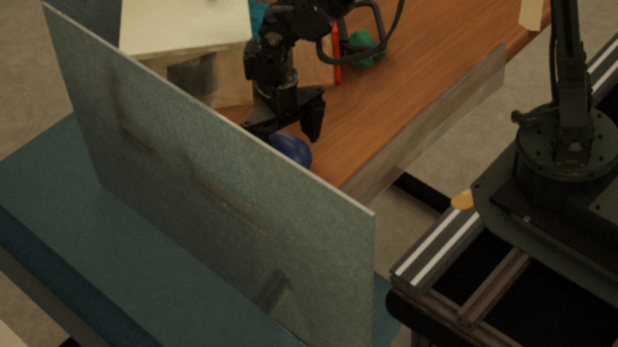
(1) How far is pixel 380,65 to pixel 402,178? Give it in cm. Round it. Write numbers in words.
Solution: seventy-five centimetres
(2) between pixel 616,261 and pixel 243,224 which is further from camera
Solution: pixel 243,224
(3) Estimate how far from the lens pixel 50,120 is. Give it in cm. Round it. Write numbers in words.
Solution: two hundred nine centimetres
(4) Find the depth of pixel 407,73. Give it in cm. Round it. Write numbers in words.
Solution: one hundred eleven centimetres
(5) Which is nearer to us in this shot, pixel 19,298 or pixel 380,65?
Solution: pixel 380,65
